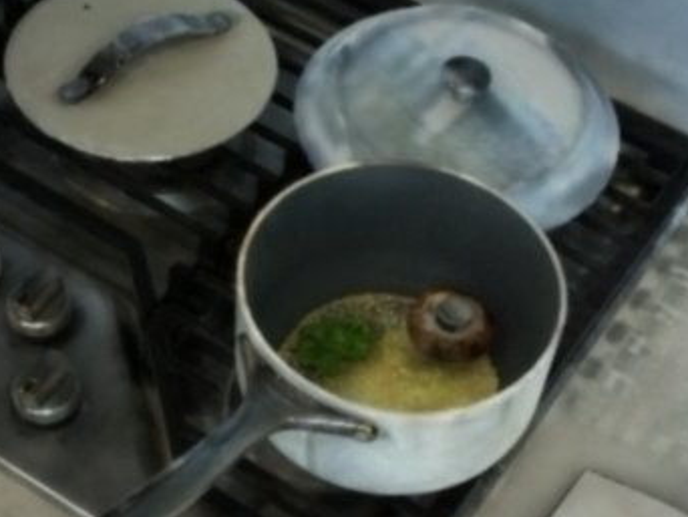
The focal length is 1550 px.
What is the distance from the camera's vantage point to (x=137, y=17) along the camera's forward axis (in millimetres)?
1202

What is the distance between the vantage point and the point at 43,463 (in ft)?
3.28

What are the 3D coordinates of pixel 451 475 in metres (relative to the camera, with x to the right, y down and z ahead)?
(0.065, 0.130, 0.926)

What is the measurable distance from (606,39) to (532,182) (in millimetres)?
204

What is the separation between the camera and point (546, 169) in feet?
3.66

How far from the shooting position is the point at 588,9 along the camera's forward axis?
1.24 m

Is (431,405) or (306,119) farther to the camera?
(306,119)

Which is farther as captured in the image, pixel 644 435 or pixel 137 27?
pixel 137 27

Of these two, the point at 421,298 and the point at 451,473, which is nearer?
the point at 451,473

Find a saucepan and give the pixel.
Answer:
[292,246]

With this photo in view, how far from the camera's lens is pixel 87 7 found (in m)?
1.20

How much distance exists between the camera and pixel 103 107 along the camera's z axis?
3.729 ft

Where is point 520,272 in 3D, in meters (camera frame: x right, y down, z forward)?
(0.113, 0.009, 0.999)

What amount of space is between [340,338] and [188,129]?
0.744 ft

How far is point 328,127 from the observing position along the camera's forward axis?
1129 millimetres

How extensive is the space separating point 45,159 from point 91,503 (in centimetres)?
32.6

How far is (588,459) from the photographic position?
3.428 feet

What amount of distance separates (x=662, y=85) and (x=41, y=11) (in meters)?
0.49

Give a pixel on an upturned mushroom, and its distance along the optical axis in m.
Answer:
(451, 314), 1.003 m
